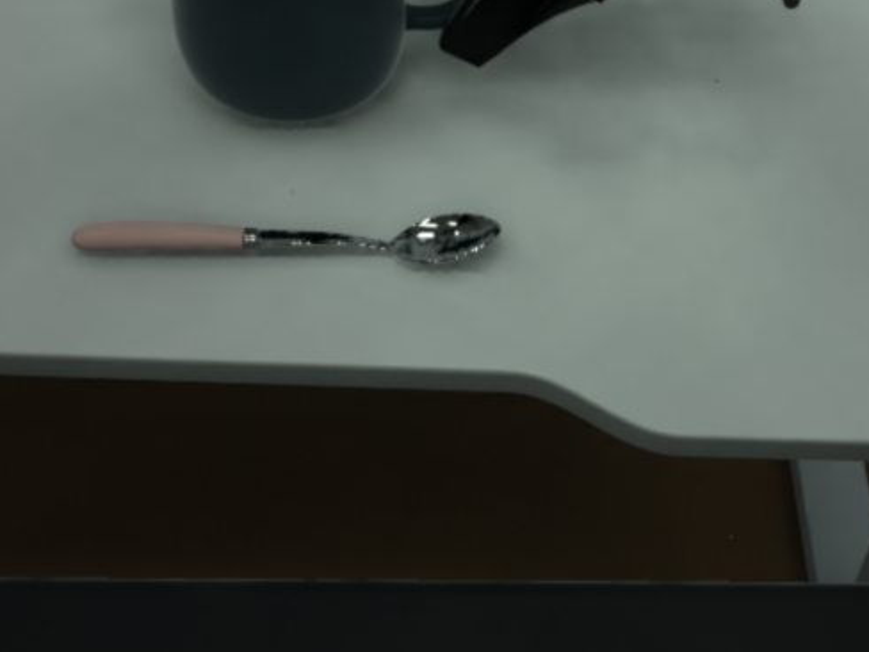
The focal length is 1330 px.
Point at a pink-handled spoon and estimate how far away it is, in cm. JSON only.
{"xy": [472, 230], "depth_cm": 50.1}
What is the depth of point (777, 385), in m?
0.470
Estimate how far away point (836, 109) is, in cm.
59.0
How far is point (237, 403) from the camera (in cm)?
136.3
